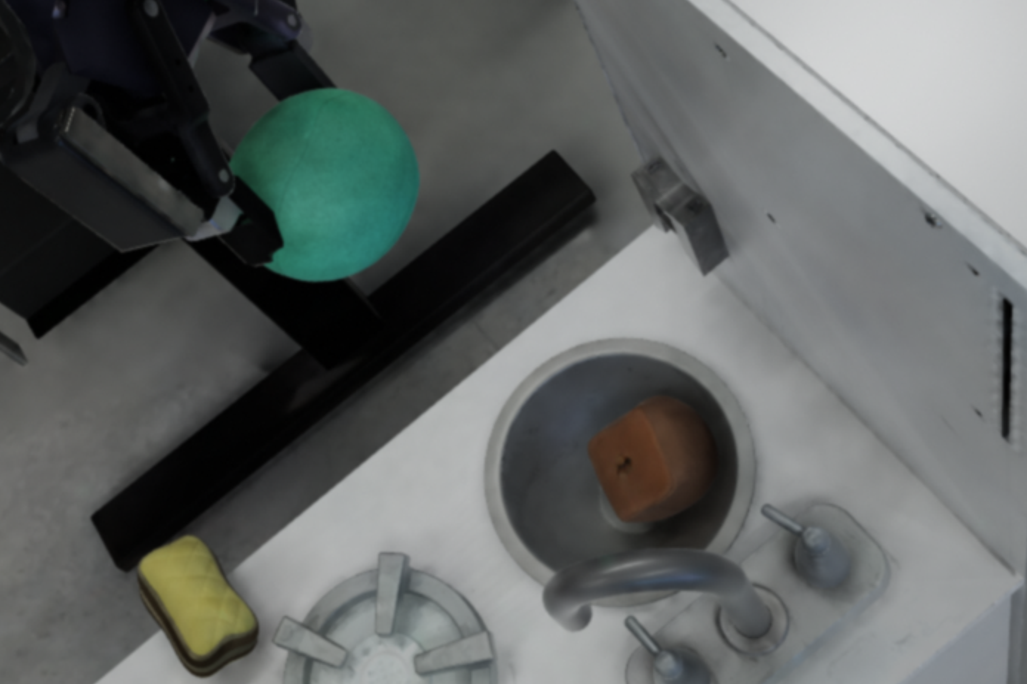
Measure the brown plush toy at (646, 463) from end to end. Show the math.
Physical size ≈ 7.5 cm
Edges: (601, 486), (711, 431)
Size in the image = √((711 - 601)² + (486 - 431)²) = 123 px
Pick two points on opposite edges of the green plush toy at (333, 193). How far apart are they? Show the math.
Physical size ≈ 6.5 cm
Edges: (301, 93), (359, 273)
Size in the image = √((359 - 301)² + (273 - 93)²) = 189 px
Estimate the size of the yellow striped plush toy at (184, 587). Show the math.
Physical size ≈ 8.3 cm
Edges: (159, 548), (233, 661)
Size in the image = √((233 - 159)² + (661 - 548)²) = 135 px
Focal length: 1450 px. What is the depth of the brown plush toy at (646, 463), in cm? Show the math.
Depth = focal length · physical size / size in the image = 1450 · 7.5 / 123 = 88.4 cm
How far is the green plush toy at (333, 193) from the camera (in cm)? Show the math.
Depth = focal length · physical size / size in the image = 1450 · 6.5 / 189 = 49.9 cm
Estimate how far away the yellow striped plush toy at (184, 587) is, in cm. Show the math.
Depth = focal length · physical size / size in the image = 1450 · 8.3 / 135 = 89.1 cm
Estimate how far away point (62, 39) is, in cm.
42.9
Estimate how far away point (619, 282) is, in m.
0.93
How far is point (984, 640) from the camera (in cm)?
87.8
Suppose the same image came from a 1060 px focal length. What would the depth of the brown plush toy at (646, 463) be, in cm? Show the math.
Depth = focal length · physical size / size in the image = 1060 · 7.5 / 123 = 64.6 cm
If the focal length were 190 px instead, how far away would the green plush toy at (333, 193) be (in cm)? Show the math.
Depth = focal length · physical size / size in the image = 190 · 6.5 / 189 = 6.5 cm
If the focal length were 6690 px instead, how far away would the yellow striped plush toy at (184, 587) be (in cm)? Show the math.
Depth = focal length · physical size / size in the image = 6690 · 8.3 / 135 = 411.3 cm
